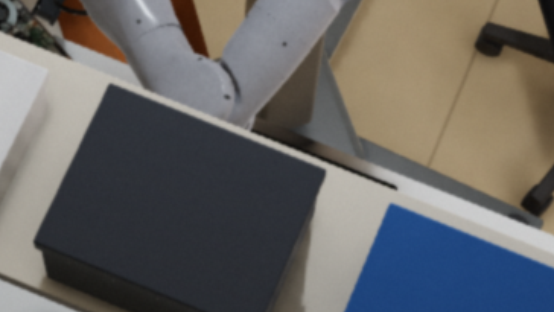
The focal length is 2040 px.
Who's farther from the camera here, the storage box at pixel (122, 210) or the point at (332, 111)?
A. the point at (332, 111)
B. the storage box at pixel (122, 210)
A
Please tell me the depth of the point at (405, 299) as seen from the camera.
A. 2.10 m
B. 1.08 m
A
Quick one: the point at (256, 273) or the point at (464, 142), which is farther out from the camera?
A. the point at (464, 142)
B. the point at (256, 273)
A
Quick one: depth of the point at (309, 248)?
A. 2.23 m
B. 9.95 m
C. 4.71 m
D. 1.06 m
A
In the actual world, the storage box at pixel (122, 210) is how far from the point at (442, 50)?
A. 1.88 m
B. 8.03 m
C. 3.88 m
A
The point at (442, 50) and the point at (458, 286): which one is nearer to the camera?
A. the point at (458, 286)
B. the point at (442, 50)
A
